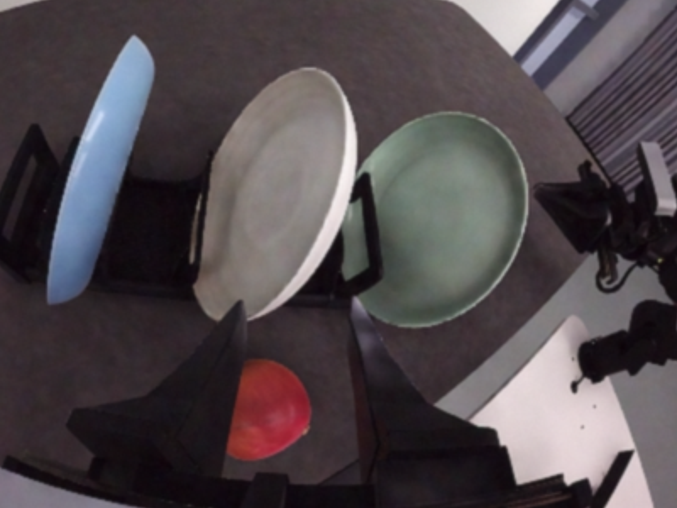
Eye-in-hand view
The blue plate located at (107, 158) lies at roughly 0.15 m from the camera.
From where the picture was taken, the spot at (347, 410) is about 0.32 m away.
The z-distance from the camera to the spot at (46, 127) is 0.31 m.
